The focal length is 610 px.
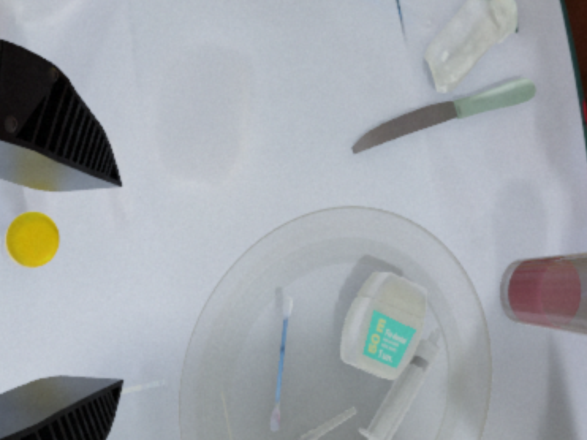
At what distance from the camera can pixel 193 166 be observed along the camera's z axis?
1.122 feet

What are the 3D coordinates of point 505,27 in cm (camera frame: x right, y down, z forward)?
(17.4, -16.4, 47.1)

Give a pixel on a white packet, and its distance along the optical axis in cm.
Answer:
(499, 15), 46.1 cm

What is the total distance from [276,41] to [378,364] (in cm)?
21.1

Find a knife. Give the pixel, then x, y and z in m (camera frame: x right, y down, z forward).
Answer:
(510,89), at (0.172, -0.107, 0.460)

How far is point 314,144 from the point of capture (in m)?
0.381

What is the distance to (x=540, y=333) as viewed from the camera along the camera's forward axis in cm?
47.6

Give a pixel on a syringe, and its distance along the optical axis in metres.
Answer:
[413, 369], 0.380 metres

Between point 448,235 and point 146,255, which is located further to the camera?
point 448,235

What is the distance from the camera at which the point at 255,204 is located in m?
0.359

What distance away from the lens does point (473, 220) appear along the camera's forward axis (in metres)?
0.444

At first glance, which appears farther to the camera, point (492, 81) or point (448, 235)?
point (492, 81)

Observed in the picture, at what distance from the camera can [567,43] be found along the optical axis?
0.524 metres

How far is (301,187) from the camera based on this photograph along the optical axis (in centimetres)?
37.4

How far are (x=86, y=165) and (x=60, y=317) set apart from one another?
17.0cm

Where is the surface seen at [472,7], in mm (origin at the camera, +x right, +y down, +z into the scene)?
(138, -171, 449)

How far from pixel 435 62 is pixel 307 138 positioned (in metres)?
0.121

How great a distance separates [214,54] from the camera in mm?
352

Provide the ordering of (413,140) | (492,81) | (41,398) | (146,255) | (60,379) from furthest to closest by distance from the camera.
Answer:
(492,81)
(413,140)
(146,255)
(60,379)
(41,398)

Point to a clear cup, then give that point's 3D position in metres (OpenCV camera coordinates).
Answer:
(568, 299), at (0.188, 0.053, 0.384)

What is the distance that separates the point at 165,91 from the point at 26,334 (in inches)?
6.02
